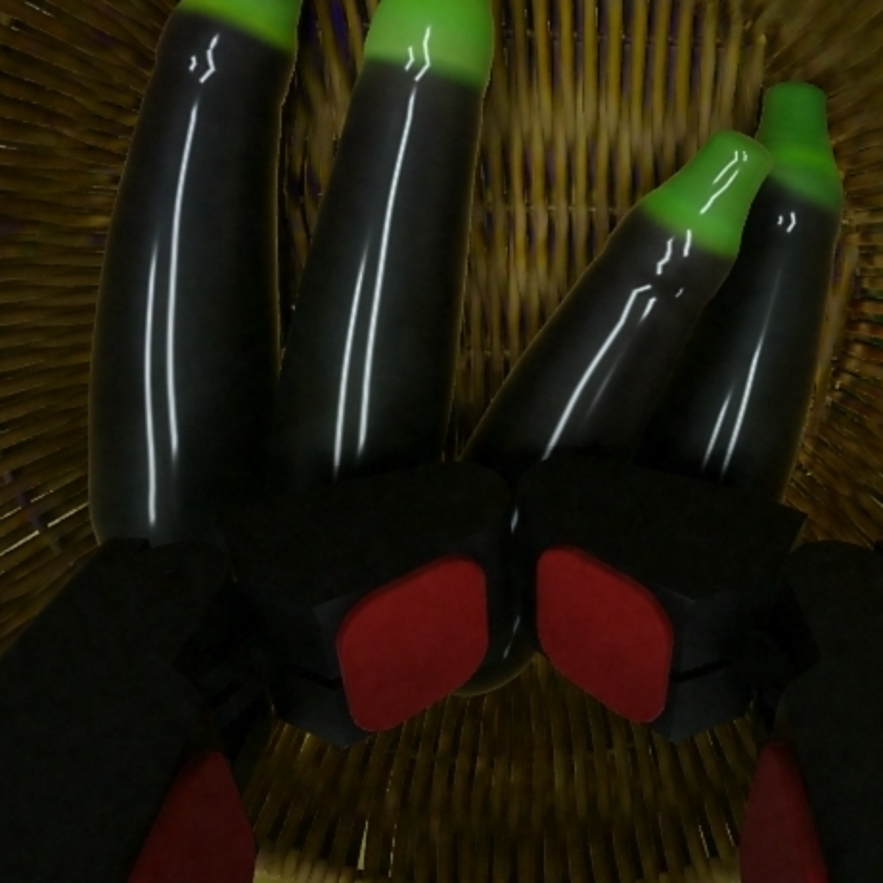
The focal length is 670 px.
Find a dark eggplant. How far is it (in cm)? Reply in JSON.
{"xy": [368, 242], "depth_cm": 14.5}
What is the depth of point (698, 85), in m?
0.17
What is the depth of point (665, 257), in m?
0.14
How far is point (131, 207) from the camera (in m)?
0.14
